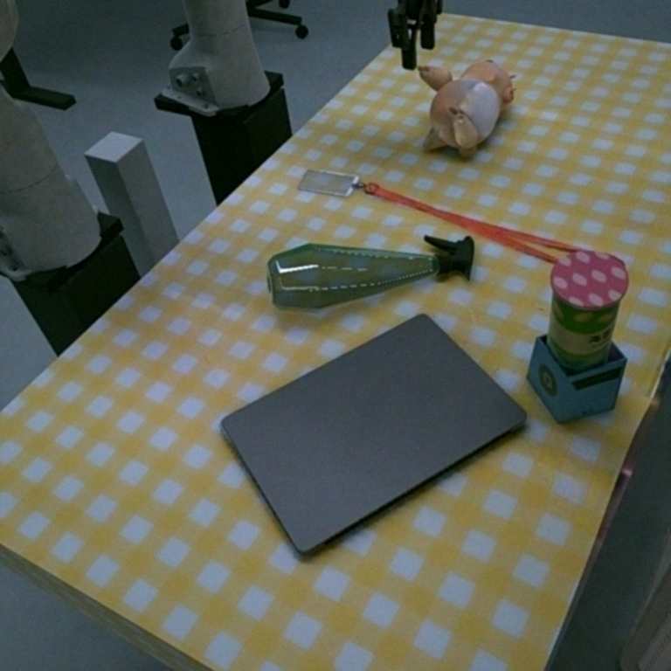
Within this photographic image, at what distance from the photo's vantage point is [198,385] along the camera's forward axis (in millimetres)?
911

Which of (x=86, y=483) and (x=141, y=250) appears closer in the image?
(x=86, y=483)

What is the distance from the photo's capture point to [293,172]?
121.5cm

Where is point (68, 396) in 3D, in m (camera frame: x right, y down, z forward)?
(-0.353, 0.080, 0.924)

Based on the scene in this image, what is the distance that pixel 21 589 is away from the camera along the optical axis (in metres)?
1.52

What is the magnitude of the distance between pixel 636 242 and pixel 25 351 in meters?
1.68

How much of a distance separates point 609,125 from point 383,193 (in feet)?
1.38

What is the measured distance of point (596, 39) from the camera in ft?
4.63

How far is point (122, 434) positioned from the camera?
871 mm

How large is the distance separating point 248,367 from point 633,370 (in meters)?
0.48

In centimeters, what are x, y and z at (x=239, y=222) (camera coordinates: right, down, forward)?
(-15.5, -18.4, 113.7)

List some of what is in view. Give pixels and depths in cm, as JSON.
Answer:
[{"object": "green spray bottle", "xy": [307, 273], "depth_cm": 90.6}, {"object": "blue box", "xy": [586, 398], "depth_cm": 78.9}, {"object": "green can", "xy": [590, 343], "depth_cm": 70.8}, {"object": "orange plush animal", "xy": [477, 104], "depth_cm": 113.7}, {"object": "grey laptop", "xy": [324, 466], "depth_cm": 78.7}, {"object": "red lanyard", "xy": [346, 183], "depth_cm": 117.4}]

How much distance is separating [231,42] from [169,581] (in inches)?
37.84

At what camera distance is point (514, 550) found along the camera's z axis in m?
0.71

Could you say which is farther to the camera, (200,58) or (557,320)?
(200,58)

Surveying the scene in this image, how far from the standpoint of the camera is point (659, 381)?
2.740 feet

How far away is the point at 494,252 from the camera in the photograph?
102.0cm

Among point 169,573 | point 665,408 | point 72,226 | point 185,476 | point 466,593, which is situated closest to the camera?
point 466,593
